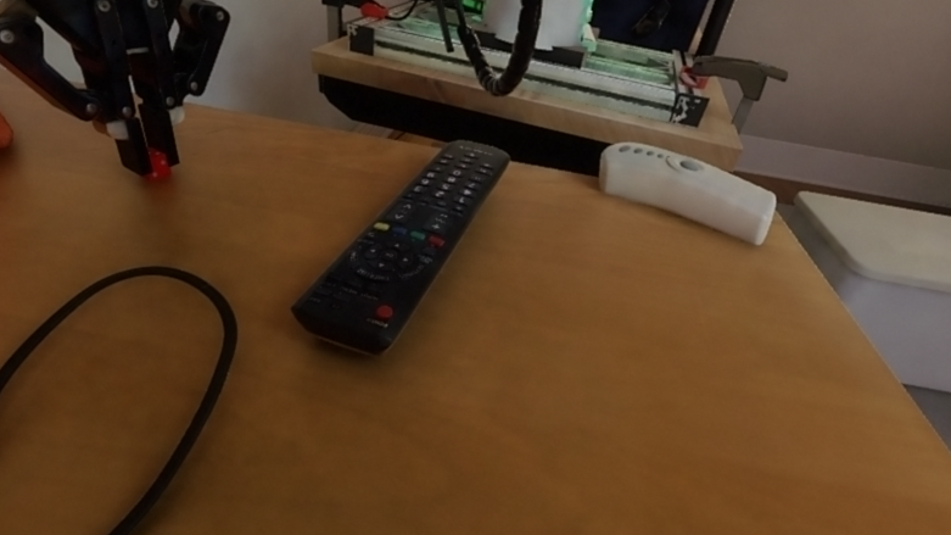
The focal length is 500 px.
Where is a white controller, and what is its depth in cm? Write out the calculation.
Position in the image: (671, 180)
Edges: (601, 159), (771, 218)
Apparent size = √((771 - 601)² + (218 - 159)²) = 180 px
True size ≈ 12.8 cm
Depth = focal length · true size / apparent size = 500 · 12.8 / 180 = 35.6 cm
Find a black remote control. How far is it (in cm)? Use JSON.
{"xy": [392, 266], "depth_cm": 25.3}
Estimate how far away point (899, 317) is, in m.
1.276
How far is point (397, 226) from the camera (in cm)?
28.2
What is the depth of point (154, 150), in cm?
33.3
